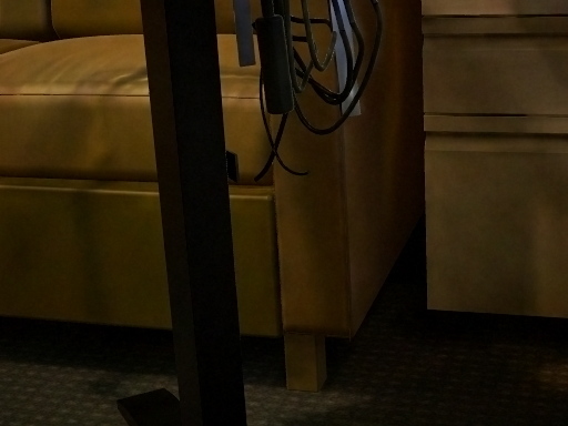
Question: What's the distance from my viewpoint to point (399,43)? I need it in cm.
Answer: 186 cm

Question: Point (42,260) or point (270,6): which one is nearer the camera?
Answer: Point (270,6)

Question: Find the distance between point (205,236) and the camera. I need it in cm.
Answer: 117 cm

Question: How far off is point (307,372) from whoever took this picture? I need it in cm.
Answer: 168 cm

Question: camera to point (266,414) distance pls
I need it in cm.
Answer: 164 cm

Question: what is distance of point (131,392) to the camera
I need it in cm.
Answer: 172 cm

